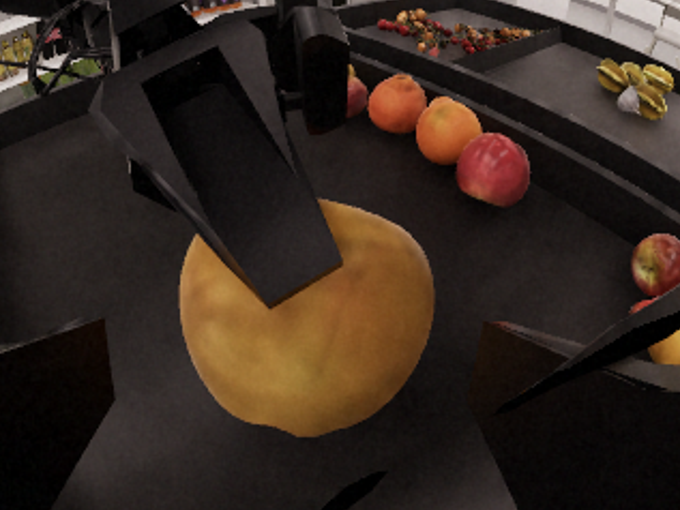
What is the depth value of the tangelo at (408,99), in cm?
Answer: 60.0
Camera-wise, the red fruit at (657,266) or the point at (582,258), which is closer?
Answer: red fruit at (657,266)
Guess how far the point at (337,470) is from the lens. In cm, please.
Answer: 30.8
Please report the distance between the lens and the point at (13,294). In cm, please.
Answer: 39.5
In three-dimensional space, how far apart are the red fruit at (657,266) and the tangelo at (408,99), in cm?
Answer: 42.0
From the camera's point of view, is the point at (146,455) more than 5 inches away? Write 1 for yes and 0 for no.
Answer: 1
